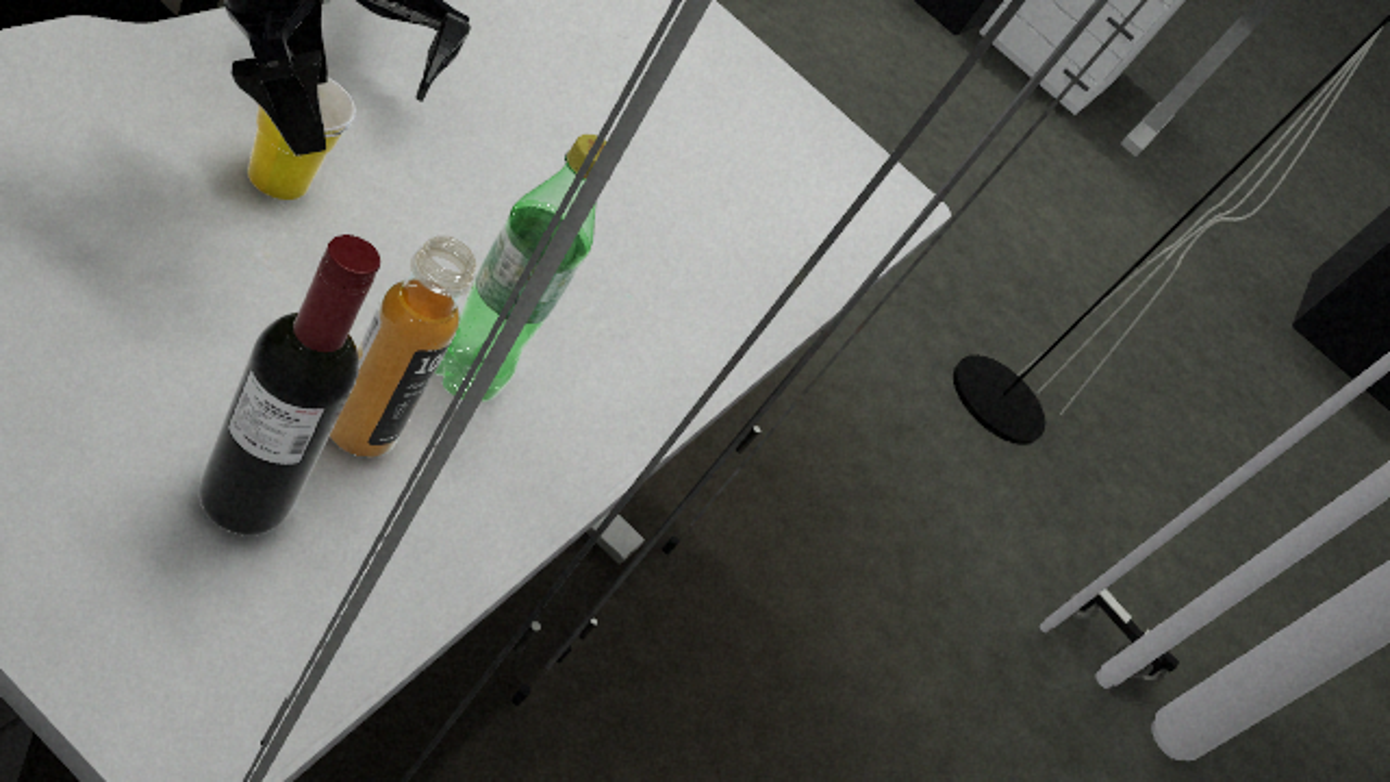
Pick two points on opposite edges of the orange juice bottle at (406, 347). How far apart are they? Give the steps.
Actual size ≈ 5.2 cm
Endpoints: (367, 328), (438, 364)
Size in pixels = sqrt((438 - 367)^2 + (364 - 328)^2) = 80 px
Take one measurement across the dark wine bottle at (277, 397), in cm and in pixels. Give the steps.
Actual size ≈ 6.0 cm
Endpoints: (239, 381), (336, 422)
Size in pixels = sqrt((336 - 239)^2 + (422 - 381)^2) = 105 px
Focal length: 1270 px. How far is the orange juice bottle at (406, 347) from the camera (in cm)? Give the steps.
Distance from the camera = focal length * actual size / size in pixels = 1270 * 5.2 / 80 = 82.5 cm
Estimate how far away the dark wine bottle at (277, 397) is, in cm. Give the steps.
Distance from the camera = focal length * actual size / size in pixels = 1270 * 6.0 / 105 = 72.6 cm
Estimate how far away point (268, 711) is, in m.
0.75
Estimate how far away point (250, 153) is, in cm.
104.4
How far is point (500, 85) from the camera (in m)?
1.28
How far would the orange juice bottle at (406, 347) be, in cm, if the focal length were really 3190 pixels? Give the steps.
Distance from the camera = focal length * actual size / size in pixels = 3190 * 5.2 / 80 = 207.3 cm
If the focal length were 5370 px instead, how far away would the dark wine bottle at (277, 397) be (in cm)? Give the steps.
Distance from the camera = focal length * actual size / size in pixels = 5370 * 6.0 / 105 = 306.9 cm
